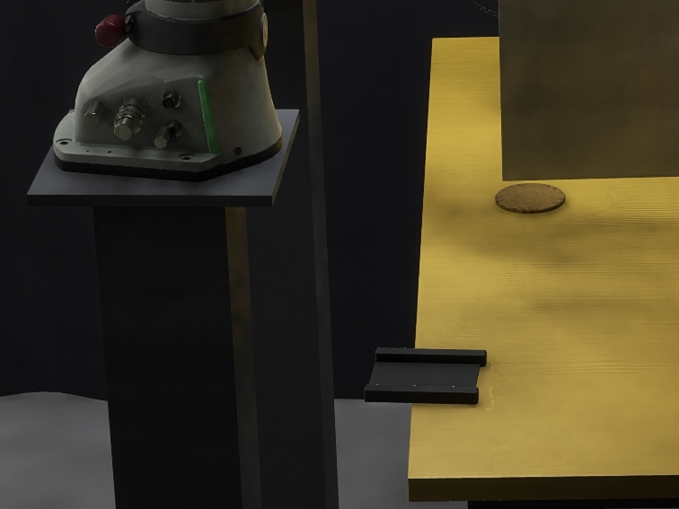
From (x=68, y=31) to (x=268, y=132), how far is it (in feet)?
4.723

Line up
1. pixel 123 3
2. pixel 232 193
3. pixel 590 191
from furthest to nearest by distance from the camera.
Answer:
pixel 123 3
pixel 590 191
pixel 232 193

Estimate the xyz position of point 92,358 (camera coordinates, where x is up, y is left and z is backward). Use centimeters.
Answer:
(-15.7, 37.2, -455.5)

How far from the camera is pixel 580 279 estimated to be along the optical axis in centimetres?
315.1

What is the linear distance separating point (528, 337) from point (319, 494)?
0.820 metres

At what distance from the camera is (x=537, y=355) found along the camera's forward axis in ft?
9.812

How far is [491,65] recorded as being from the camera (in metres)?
3.749

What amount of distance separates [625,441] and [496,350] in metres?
0.233

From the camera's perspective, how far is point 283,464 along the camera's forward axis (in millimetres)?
3778

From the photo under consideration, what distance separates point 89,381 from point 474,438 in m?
1.816

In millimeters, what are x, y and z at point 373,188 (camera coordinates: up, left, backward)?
(97, -49, -4401)

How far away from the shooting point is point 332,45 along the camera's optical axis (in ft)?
14.172

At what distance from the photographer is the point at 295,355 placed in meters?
3.715

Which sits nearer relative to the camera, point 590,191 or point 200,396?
point 200,396

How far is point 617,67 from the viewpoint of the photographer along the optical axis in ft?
9.860

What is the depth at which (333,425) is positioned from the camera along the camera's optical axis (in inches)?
152.60

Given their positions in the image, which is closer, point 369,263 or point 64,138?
point 64,138
